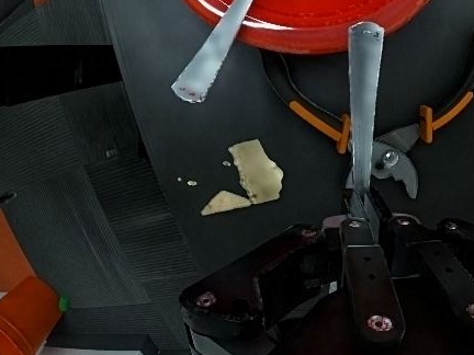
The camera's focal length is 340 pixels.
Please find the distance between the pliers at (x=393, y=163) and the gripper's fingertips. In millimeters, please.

approx. 71 millimeters

